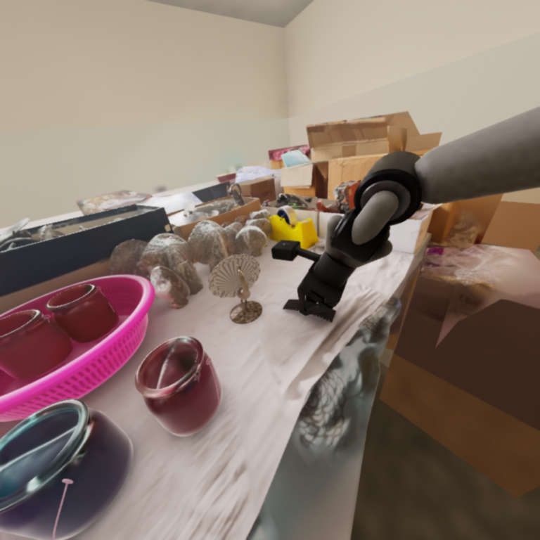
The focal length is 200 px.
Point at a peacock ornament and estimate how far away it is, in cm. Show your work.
Position in the image: (238, 274)
Endpoints: (233, 255), (236, 323)
Size in pixels = sqrt((236 - 233)^2 + (323 - 255)^2) = 68 px
Actual size: about 14.1 cm
Depth = focal length * actual size / size in pixels = 200 * 14.1 / 68 = 41.5 cm
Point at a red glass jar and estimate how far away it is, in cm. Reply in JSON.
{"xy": [195, 391], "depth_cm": 21.9}
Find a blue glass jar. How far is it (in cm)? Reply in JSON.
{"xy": [81, 460], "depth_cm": 17.5}
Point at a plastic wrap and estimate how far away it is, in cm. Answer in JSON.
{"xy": [496, 276], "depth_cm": 47.1}
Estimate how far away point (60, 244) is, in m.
0.419
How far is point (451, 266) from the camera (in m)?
0.539
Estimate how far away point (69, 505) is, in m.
0.168
